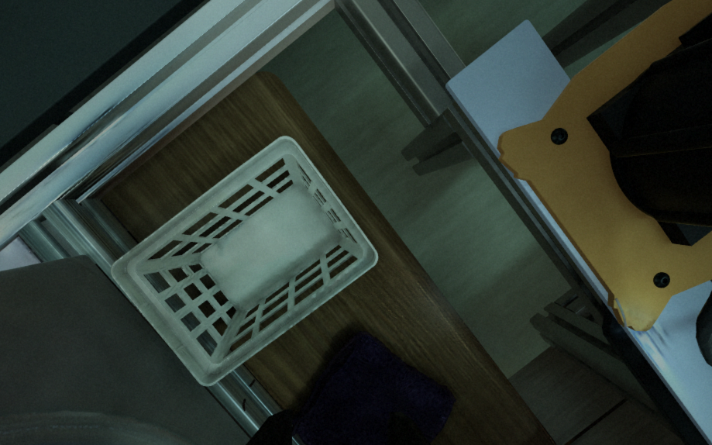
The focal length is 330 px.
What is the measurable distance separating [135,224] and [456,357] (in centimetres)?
29.6

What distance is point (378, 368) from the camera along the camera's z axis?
0.27 metres

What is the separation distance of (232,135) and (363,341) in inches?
7.91

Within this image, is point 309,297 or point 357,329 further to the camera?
point 357,329

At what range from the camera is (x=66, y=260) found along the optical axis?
0.21 m

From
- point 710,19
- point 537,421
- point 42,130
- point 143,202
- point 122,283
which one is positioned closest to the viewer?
point 710,19

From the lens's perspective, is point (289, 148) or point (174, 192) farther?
point (174, 192)

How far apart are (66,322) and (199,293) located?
95 millimetres

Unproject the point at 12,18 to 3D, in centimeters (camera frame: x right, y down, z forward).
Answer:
(-39.7, -23.6, 37.8)

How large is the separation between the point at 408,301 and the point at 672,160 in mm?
193

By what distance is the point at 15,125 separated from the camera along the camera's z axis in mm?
386

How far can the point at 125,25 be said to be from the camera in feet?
1.25

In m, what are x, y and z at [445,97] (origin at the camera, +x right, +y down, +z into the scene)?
(0.064, -0.090, 0.234)

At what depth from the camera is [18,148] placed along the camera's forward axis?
406mm

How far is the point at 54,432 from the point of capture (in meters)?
0.15

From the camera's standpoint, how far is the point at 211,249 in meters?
0.27

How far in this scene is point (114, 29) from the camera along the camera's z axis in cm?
38.2
